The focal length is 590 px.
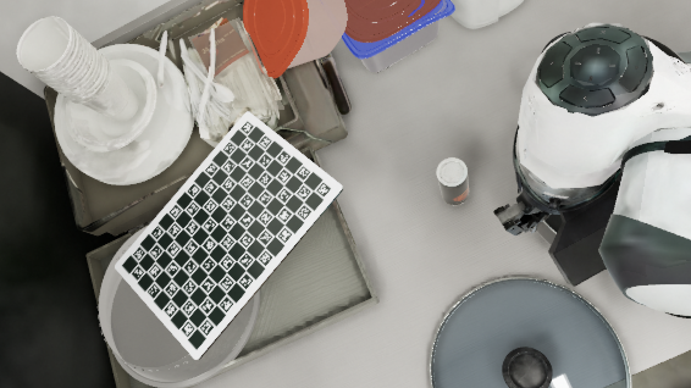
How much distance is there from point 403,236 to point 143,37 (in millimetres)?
550

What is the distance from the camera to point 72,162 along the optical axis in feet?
3.09

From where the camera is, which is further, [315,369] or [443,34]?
[443,34]

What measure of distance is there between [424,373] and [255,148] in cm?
39.1

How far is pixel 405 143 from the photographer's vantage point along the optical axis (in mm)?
918

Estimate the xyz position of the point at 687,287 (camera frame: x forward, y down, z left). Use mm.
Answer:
(379, 59, -215)

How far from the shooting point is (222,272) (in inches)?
31.67

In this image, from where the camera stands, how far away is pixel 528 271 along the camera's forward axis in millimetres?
820

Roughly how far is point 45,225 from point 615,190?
77.5 centimetres

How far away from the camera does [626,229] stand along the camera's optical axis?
405 mm

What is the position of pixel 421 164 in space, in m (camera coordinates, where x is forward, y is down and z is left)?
(0.902, -0.045, -0.115)

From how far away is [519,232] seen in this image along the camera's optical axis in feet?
2.19

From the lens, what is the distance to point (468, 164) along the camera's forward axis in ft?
2.90

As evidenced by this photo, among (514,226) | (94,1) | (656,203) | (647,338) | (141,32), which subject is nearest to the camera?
(656,203)

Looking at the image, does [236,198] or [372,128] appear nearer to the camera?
[236,198]

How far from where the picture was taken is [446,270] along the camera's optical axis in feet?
2.77

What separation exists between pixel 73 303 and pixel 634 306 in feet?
2.54

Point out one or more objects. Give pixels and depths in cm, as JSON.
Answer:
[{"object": "container", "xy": [325, 34], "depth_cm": 86.2}, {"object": "checkered calibration board", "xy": [252, 195], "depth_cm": 82.8}]
